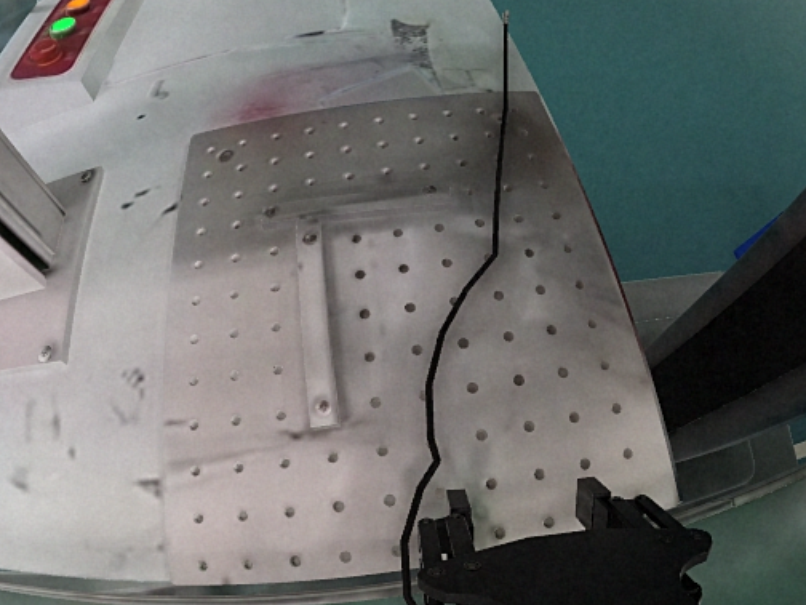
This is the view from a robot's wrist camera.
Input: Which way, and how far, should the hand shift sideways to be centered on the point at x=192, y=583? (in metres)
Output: Left: 0.158 metres.
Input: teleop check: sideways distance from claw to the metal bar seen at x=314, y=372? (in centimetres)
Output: Left: 9.6 centimetres.
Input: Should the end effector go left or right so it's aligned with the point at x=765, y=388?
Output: Right.
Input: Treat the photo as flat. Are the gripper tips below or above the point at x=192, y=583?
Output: Above.
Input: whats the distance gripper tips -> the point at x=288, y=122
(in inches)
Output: Approx. 11.8 inches.
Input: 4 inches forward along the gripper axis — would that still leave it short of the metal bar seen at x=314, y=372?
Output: No.
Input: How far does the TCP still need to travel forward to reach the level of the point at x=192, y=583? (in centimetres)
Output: Approx. 1.7 centimetres.
